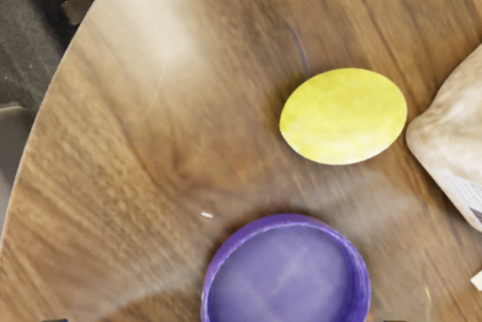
1. Robot self-check: advance 93 millimetres in gripper direction; still short of the lemon?
No.
2. Robot self-check: advance 150 millimetres in gripper direction; still short of the point at (252, 252)?
No.
3. Determine the vertical component, in the gripper camera image, of the lemon's offset from the gripper's pointing line. Say it as you would aloud.
Forty-seven millimetres up.
4. Quick one: lateral offset from the jaws to the lemon? Say it as you would aloud.
Forty-one millimetres right.
5. Sideways move to line up with the point at (252, 252), please. Say it as you would aloud.
Twelve millimetres right.
